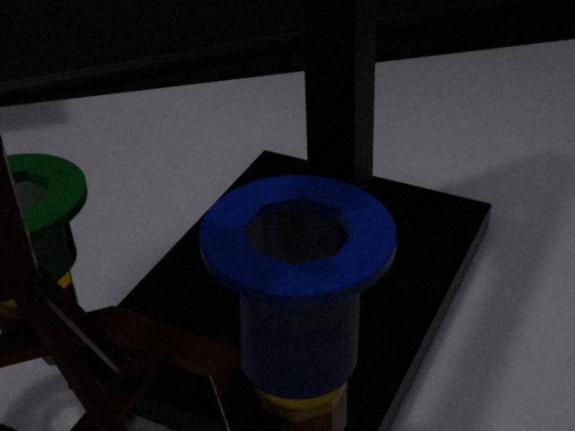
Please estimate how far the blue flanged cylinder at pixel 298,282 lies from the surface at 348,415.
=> Estimated: 4.3 inches.
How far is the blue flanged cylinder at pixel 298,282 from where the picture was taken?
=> It's roughly 6.7 inches from the lens.
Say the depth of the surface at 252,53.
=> The surface at 252,53 sits about 30.6 inches away.
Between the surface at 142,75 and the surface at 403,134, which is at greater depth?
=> The more distant is the surface at 142,75.
